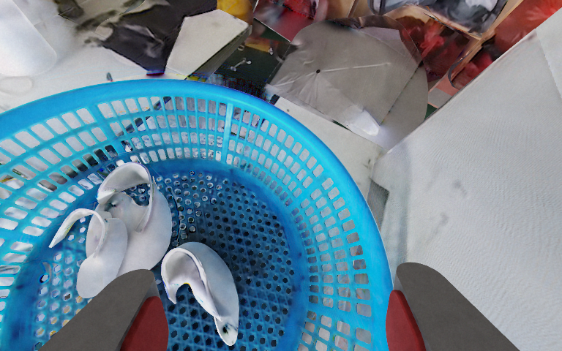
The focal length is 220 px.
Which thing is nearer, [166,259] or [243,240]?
[166,259]

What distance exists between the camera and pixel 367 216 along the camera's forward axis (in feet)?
0.931

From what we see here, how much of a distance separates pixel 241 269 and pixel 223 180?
6.36 inches

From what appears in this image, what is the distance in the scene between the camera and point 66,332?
7.5cm

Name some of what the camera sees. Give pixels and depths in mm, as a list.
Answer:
- blue mesh basket (15, 336): 271 mm
- curled white sheet (203, 273): 286 mm

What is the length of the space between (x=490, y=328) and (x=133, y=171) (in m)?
0.419

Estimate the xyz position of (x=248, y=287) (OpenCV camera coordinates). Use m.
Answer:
(-0.050, 0.173, 0.338)

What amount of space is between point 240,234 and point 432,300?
0.320 meters

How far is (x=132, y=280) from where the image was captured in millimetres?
96

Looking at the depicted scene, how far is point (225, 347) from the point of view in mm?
302

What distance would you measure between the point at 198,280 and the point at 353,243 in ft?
0.693

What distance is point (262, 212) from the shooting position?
0.397 m

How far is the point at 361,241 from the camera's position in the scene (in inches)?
11.07

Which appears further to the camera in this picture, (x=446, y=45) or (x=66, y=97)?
(x=446, y=45)

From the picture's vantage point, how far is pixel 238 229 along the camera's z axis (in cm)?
37.6

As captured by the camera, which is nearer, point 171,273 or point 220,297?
point 220,297

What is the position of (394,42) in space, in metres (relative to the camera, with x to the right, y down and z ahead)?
(0.626, -0.731, 1.203)

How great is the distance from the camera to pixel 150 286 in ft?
0.304
